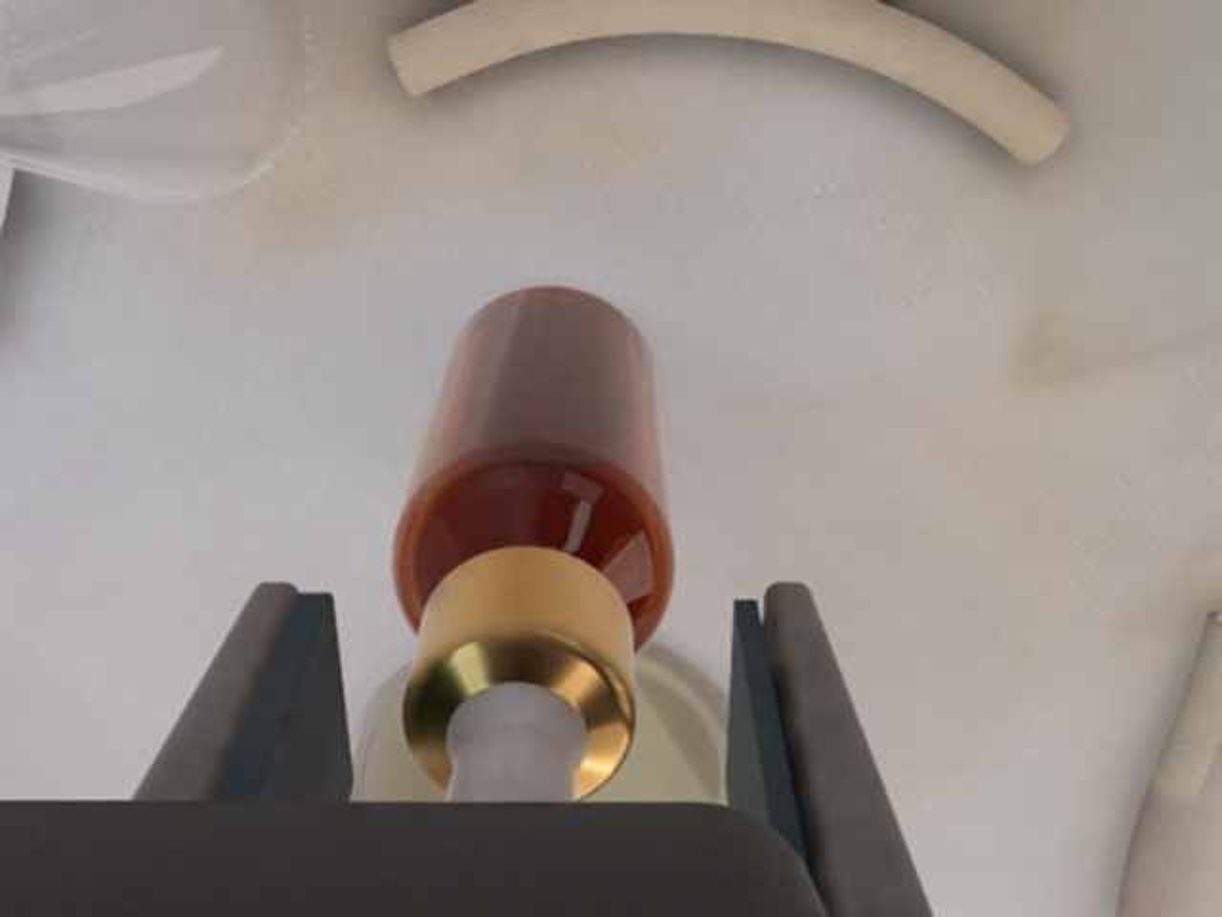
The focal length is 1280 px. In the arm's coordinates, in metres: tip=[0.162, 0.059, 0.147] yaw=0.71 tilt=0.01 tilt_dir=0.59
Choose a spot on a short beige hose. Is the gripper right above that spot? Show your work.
Short beige hose: at (453, 58)
Where the gripper would land: (559, 384)
Offset right in the picture: about -0.012 m
Offset up in the picture: about 0.046 m
Picture right, in the arm's axes = (cos(yaw), sin(yaw)) = (cos(0.71), sin(0.71)) = (0.758, 0.652)
Picture up, in the arm's axes = (-sin(yaw), cos(yaw)) = (-0.652, 0.758)
Move = offset right * picture right + offset up * picture up = -0.012 * (0.758, 0.652) + 0.046 * (-0.652, 0.758) = (-0.039, 0.027) m
New position = tip + move = (0.162, 0.059) + (-0.039, 0.027) = (0.123, 0.086) m
Length of the move = sqrt((-0.039)^2 + 0.027^2) = 0.047 m
Lined up (within 0.02 m)? 0.047 >= 0.02, so no
